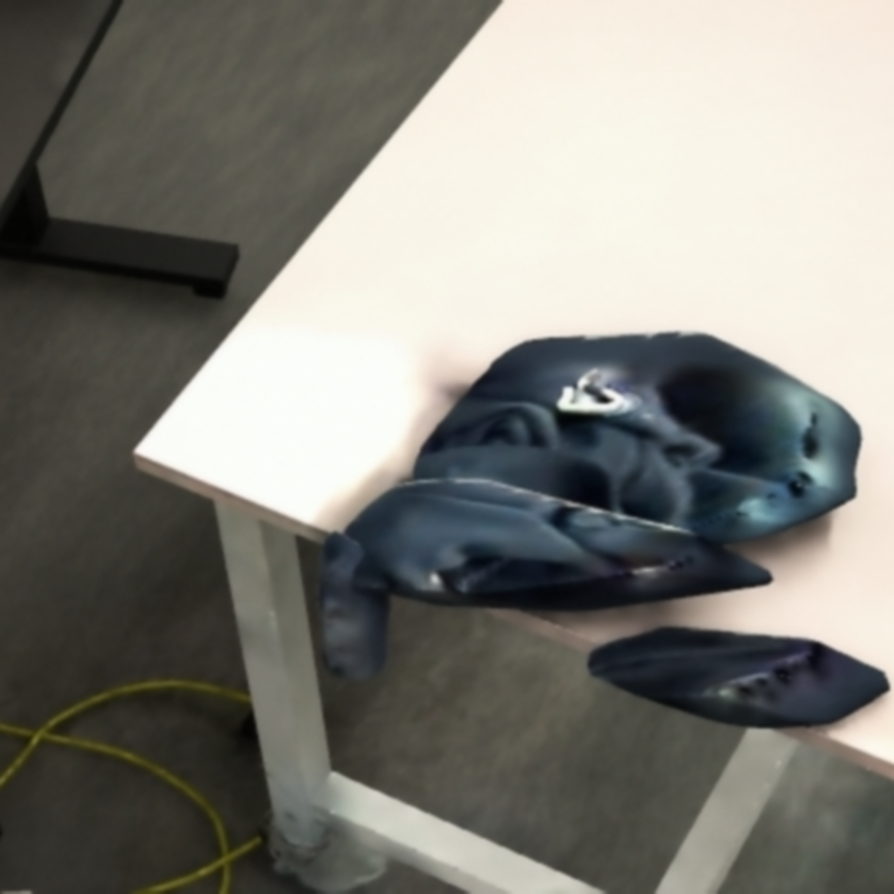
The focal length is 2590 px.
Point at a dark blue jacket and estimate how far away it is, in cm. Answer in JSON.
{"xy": [553, 474], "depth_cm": 224.7}
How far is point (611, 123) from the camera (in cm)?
261.7
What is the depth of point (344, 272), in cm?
248.3
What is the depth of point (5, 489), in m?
3.345
